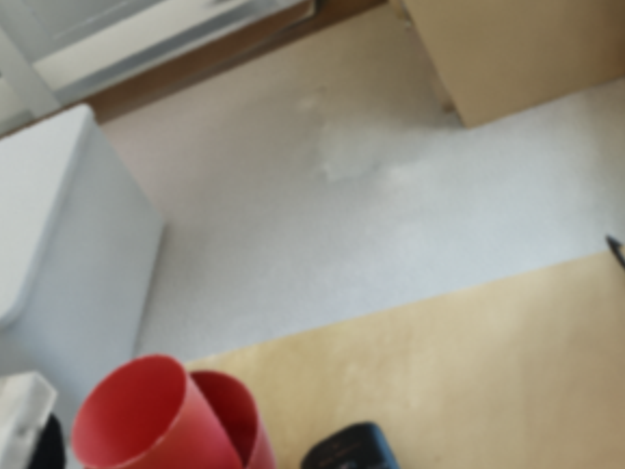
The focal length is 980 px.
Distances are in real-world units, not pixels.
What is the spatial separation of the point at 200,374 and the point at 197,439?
0.074 meters

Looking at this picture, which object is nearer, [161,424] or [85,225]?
[161,424]

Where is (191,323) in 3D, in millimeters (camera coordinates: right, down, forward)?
(-248, 182, 1978)

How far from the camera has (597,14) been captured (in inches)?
72.28

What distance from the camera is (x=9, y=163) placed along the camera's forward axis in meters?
2.073

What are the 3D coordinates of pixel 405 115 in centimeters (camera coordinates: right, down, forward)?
(19.6, -25.6, 215.5)

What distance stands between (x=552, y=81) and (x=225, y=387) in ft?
4.890

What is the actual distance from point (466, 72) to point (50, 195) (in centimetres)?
83.6

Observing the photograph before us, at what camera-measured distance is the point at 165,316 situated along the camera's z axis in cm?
203.4

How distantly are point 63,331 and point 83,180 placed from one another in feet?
1.195

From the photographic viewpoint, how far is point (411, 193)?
6.412 feet

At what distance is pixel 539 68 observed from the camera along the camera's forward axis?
1913 mm

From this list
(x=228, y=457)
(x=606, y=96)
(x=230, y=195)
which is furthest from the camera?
(x=230, y=195)

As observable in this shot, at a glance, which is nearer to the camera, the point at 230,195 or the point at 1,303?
the point at 1,303

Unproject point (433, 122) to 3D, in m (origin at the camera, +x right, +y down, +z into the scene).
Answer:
(0.248, -0.234, 2.091)

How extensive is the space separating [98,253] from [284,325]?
1.386ft

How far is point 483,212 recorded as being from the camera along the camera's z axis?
1821 millimetres

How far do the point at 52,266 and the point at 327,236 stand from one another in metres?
0.551

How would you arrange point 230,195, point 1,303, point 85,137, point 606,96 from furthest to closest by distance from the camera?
1. point 230,195
2. point 85,137
3. point 606,96
4. point 1,303

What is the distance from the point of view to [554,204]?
175.5cm

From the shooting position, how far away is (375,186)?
2.023 meters

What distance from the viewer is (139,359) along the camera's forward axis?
549mm

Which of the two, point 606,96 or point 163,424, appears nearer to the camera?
point 163,424
